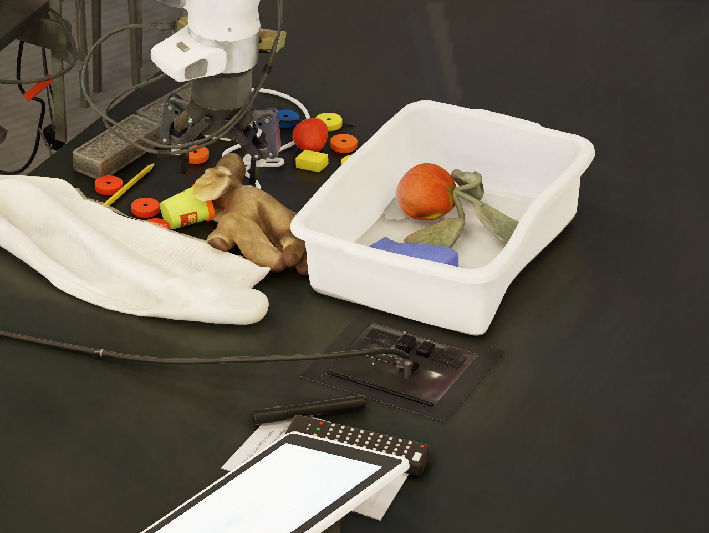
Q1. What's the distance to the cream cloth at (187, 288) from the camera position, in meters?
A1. 3.41

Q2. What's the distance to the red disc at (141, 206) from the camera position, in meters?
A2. 3.62

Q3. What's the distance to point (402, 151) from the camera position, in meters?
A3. 3.66

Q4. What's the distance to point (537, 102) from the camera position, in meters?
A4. 3.88

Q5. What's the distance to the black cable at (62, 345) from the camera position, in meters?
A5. 3.36

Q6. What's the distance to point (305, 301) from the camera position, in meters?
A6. 3.46

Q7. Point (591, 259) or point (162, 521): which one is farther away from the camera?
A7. point (591, 259)

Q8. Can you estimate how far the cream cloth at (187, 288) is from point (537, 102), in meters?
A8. 0.70

